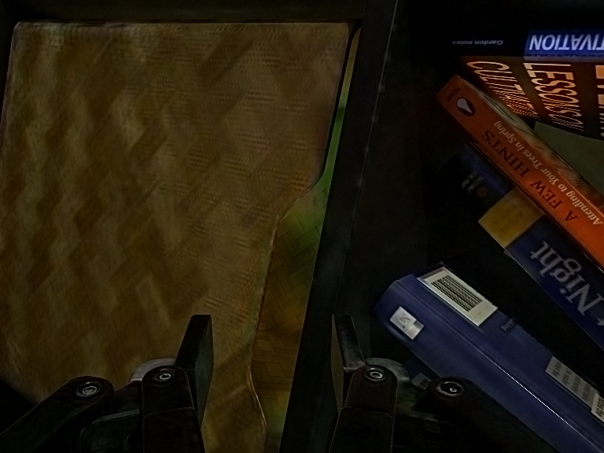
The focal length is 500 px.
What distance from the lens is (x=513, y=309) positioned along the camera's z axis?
0.32 meters

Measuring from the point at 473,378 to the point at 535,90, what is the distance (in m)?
0.17

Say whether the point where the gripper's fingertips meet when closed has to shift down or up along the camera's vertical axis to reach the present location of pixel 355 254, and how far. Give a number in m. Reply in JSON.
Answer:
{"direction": "up", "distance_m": 0.027}

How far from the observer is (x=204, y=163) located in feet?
0.96

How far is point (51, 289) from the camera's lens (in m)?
0.37

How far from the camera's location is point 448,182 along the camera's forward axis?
0.31 metres

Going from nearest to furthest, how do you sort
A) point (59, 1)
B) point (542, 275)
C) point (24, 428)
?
1. point (24, 428)
2. point (542, 275)
3. point (59, 1)

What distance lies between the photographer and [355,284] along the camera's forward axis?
0.826ft

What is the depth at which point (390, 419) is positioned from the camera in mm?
112

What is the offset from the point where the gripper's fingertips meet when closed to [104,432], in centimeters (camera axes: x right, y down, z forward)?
(-3.9, 1.2, -5.8)

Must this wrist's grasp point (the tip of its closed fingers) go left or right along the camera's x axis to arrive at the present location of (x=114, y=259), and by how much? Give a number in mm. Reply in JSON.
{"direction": "left", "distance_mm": 116}

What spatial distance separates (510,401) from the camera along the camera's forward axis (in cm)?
23.8

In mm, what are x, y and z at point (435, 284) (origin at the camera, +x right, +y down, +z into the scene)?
(75, 33, 290)

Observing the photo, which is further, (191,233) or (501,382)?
(191,233)

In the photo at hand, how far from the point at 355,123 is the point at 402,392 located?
133 mm

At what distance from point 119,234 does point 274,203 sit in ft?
0.42

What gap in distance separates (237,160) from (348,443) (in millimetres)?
201

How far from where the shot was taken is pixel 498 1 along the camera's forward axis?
23.1cm

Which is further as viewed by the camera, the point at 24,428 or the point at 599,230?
the point at 599,230

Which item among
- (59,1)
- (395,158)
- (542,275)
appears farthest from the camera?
(59,1)

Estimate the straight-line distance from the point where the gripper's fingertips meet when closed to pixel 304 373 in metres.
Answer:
0.07

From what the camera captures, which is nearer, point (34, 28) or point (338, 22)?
point (338, 22)

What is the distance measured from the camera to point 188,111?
30.2cm

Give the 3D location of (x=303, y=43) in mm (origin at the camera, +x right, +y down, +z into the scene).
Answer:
(0, -94, 259)

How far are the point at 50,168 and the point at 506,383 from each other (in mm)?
339

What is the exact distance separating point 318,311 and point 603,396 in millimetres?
160

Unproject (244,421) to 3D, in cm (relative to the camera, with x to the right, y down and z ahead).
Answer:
(-3.1, 10.7, 27.6)
